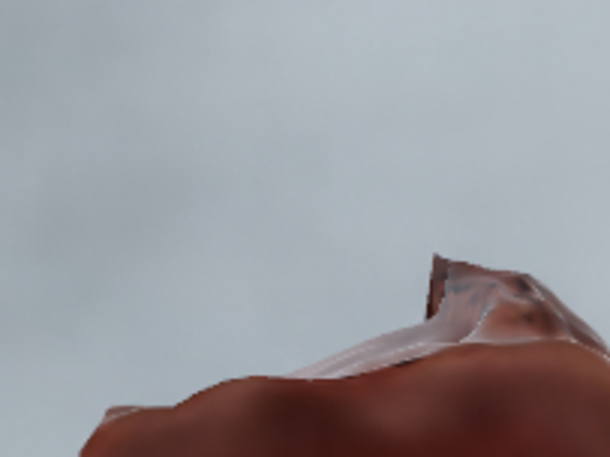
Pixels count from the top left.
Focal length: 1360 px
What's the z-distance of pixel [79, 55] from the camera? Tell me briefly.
Somewhere near 6.4 inches.
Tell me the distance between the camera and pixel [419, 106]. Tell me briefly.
6.4 inches or so.
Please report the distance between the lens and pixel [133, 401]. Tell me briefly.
6.8 inches from the camera.
